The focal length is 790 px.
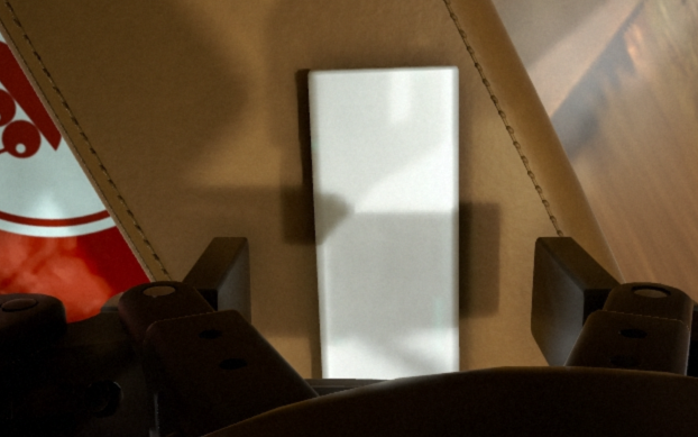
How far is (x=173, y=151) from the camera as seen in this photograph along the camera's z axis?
18.1 cm

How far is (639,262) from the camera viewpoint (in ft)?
2.947

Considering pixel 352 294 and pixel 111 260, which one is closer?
pixel 352 294

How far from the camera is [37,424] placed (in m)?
0.113

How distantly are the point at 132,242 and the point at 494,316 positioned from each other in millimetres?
89

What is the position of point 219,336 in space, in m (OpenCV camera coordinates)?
(-0.015, 0.014, 0.090)

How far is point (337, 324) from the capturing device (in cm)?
18.1

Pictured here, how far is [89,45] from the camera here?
176 mm

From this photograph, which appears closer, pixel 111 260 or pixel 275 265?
pixel 275 265

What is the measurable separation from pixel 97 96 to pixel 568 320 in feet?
0.374

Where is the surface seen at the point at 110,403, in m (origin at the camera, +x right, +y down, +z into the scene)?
(-0.035, 0.027, 0.116)

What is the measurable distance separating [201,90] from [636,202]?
0.791 metres

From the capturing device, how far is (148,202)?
0.184 meters

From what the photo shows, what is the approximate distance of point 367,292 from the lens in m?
0.178

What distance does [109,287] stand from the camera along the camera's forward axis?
40.0 cm

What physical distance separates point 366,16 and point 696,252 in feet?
2.712

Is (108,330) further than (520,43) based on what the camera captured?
No

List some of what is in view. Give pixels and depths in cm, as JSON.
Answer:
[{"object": "white rectangular block", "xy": [391, 123], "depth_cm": 16.9}]
